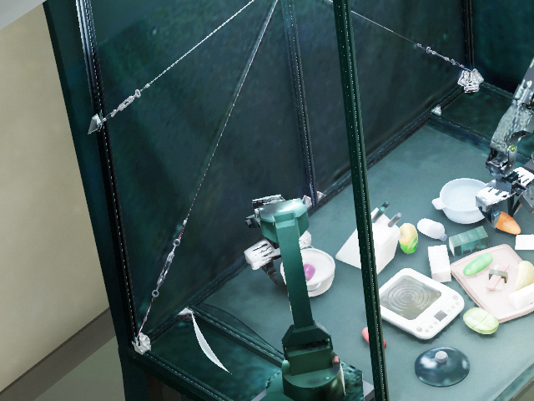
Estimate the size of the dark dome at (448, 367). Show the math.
Physical span ≈ 11.7 cm
Edge pixels: (414, 367), (469, 367)
Span in pixels = 469 - 414 = 55 px
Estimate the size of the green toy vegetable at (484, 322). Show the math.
Physical span ≈ 8.6 cm
Edge pixels: (464, 312), (497, 329)
Span in pixels = sqrt((497 - 464)^2 + (329 - 312)^2) = 37 px
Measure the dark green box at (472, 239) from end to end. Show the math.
Physical span ≈ 9.0 cm
Edge pixels: (449, 247), (487, 235)
Span in pixels = sqrt((487 - 449)^2 + (247 - 235)^2) = 40 px
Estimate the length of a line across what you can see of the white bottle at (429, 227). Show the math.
Physical span ≈ 6.3 cm
Edge pixels: (418, 223), (443, 233)
Span in pixels = sqrt((443 - 418)^2 + (233 - 223)^2) = 27 px
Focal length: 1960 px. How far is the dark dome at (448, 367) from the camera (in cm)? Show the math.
Distance from the camera = focal length * physical span / span in pixels = 1960 * 11.7 / 55 = 416.9 cm
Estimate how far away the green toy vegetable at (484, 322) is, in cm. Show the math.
Distance from the camera = focal length * physical span / span in pixels = 1960 * 8.6 / 37 = 455.6 cm
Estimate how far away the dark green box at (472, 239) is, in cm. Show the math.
Distance from the camera = focal length * physical span / span in pixels = 1960 * 9.0 / 40 = 441.0 cm
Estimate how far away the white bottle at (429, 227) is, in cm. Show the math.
Distance from the camera = focal length * physical span / span in pixels = 1960 * 6.3 / 27 = 457.3 cm
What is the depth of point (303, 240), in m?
4.366
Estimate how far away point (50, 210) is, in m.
5.140
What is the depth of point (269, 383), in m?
4.185
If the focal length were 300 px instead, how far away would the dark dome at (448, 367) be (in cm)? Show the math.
Distance from the camera = focal length * physical span / span in pixels = 300 * 11.7 / 55 = 63.8 cm
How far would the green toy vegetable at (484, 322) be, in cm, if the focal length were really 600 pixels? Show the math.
Distance from the camera = focal length * physical span / span in pixels = 600 * 8.6 / 37 = 139.5 cm
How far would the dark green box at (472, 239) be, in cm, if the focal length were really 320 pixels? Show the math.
Distance from the camera = focal length * physical span / span in pixels = 320 * 9.0 / 40 = 72.0 cm
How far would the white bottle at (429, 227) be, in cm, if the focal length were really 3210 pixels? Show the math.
Distance from the camera = focal length * physical span / span in pixels = 3210 * 6.3 / 27 = 749.0 cm
